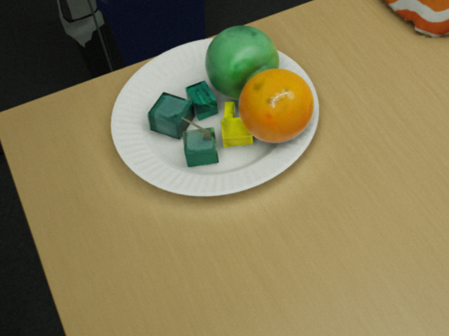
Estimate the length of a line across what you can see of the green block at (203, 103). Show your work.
Actual span: about 4.0 cm
Endpoints: (195, 83), (209, 117)
Span in pixels = sqrt((209 - 195)^2 + (117 - 83)^2) = 37 px
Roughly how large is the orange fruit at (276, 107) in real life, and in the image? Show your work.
Actual span: about 7.8 cm
Endpoints: (276, 68), (276, 143)
Span in pixels = 143 - 68 = 75 px
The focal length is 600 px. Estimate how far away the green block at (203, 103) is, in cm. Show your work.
Distance = focal length * actual span / span in pixels = 600 * 4.0 / 37 = 64.9 cm
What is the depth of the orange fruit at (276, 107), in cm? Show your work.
Distance = focal length * actual span / span in pixels = 600 * 7.8 / 75 = 62.4 cm
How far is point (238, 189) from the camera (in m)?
0.60
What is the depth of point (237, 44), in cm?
64.3
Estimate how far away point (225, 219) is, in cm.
60.5
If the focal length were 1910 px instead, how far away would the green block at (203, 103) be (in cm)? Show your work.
Distance = focal length * actual span / span in pixels = 1910 * 4.0 / 37 = 206.5 cm
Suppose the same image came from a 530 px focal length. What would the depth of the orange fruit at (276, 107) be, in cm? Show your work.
Distance = focal length * actual span / span in pixels = 530 * 7.8 / 75 = 55.1 cm
